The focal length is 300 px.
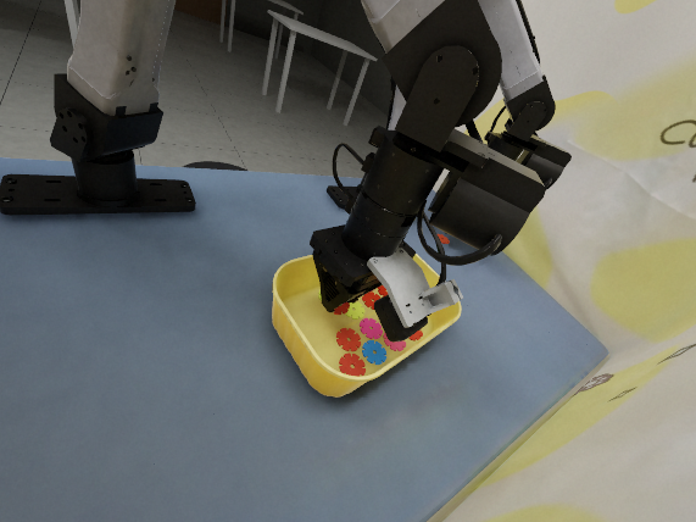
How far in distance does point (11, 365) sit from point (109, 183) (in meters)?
0.217

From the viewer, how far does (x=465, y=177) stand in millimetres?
222

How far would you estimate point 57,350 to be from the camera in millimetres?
263

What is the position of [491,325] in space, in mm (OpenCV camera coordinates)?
(246, 110, 506)

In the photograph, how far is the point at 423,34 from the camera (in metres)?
0.176

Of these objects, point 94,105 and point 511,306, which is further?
point 511,306

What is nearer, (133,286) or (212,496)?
(212,496)

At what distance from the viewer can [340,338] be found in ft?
1.217

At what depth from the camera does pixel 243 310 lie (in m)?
0.357

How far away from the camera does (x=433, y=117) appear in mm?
191

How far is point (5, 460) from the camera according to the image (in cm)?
20.6

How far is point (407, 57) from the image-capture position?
184 millimetres

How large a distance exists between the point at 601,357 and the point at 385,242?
1.823ft

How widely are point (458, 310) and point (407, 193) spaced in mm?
224

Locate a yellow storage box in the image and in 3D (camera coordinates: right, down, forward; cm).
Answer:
(305, 318), at (-5.3, 7.4, 37.6)

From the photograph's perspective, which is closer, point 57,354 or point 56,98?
point 57,354

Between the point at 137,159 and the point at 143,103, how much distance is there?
69.42 inches

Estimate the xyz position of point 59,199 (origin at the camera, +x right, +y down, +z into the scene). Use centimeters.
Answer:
(-35.1, -7.5, 36.3)
